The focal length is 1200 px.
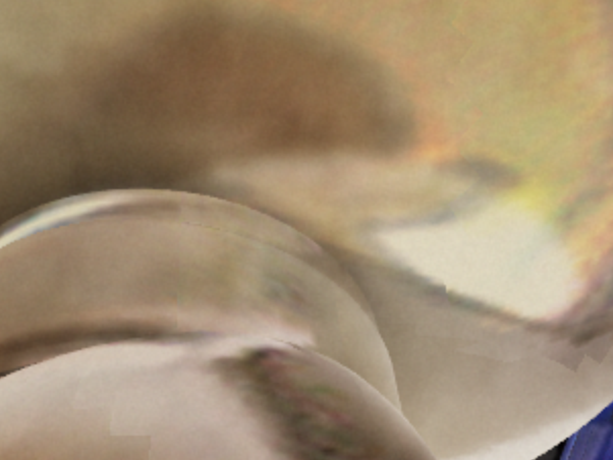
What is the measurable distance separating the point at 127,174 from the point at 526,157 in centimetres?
4.3

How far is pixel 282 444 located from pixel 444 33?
1.95 inches

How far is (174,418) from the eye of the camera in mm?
93

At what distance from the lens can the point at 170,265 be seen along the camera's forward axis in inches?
4.40

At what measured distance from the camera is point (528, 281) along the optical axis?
140mm

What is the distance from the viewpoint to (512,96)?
128 millimetres

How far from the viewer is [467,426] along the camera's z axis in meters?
0.155

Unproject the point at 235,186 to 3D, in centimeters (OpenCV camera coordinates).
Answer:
(-0.7, -0.4, 12.3)

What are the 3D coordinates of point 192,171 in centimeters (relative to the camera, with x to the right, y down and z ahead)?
(-1.2, -0.6, 12.2)

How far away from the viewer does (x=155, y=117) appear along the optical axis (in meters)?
0.120

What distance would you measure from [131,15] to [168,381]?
3.9 cm

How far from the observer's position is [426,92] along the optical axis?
124 millimetres

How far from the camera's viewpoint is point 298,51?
0.119 m

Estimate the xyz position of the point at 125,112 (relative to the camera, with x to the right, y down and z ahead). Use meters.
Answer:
(-0.018, -0.012, 0.119)

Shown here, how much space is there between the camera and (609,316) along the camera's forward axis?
6.05 inches
